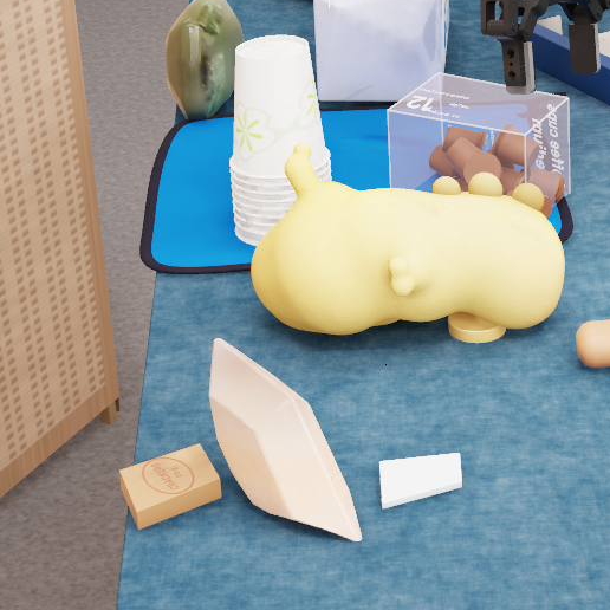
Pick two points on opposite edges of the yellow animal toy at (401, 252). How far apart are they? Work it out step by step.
Actual size: about 19.7 cm
Opposite edges: (268, 231), (563, 278)
Apparent size = sqrt((563 - 268)^2 + (278 - 231)^2) = 299 px
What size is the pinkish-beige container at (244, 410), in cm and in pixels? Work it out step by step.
Actual size: about 11.8 cm
Opposite edges: (226, 343), (311, 525)
Apparent size = sqrt((311 - 226)^2 + (525 - 343)^2) = 201 px
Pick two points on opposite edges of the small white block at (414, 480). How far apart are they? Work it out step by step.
Actual size: about 4.8 cm
Opposite edges: (380, 484), (462, 475)
Apparent size = sqrt((462 - 380)^2 + (484 - 475)^2) = 82 px
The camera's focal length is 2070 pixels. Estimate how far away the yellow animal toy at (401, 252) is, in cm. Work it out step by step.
Depth = focal length * actual size / apparent size = 2070 * 19.7 / 299 = 136.4 cm
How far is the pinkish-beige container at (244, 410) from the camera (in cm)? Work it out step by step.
Depth = focal length * actual size / apparent size = 2070 * 11.8 / 201 = 121.5 cm
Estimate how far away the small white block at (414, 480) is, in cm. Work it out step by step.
Depth = focal length * actual size / apparent size = 2070 * 4.8 / 82 = 121.2 cm
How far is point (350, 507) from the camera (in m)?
1.184
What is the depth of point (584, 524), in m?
1.176
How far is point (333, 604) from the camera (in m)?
1.117
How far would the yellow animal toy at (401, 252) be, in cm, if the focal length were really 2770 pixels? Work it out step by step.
Depth = focal length * actual size / apparent size = 2770 * 19.7 / 299 = 182.5 cm
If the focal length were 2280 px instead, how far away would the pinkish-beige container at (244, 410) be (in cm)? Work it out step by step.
Depth = focal length * actual size / apparent size = 2280 * 11.8 / 201 = 133.9 cm
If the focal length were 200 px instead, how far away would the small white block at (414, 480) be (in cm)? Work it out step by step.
Depth = focal length * actual size / apparent size = 200 * 4.8 / 82 = 11.7 cm
